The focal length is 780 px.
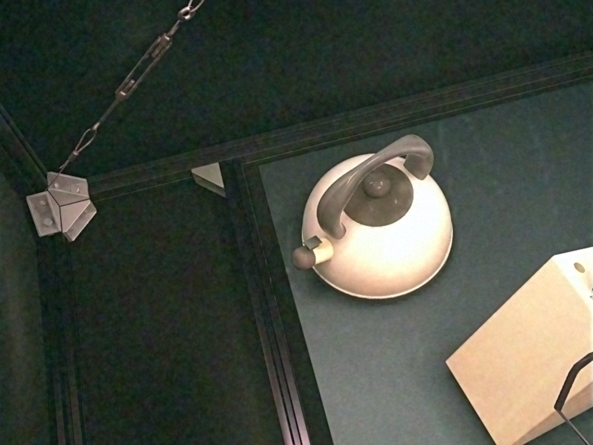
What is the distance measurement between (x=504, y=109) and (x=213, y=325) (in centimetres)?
33.2

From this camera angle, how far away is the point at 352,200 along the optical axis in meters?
0.607

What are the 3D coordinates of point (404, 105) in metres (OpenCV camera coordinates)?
(0.100, -0.108, 0.722)

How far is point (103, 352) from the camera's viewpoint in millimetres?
652

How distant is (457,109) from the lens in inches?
28.51

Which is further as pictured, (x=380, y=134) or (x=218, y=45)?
(x=380, y=134)

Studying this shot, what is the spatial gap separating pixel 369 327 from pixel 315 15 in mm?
252

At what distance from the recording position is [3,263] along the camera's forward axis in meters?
0.587

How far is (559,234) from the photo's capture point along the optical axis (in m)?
0.659

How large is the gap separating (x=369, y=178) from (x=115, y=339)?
0.252 metres

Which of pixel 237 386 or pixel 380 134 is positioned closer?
pixel 237 386

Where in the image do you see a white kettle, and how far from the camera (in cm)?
(329,236), 59.7 cm

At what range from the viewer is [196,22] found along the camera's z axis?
589 mm

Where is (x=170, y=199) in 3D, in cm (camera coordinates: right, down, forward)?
(-11.5, -2.1, 71.8)

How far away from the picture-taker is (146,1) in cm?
56.0

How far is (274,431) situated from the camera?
606 mm

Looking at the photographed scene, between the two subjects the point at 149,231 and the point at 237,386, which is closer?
the point at 237,386

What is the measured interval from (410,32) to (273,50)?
117 mm
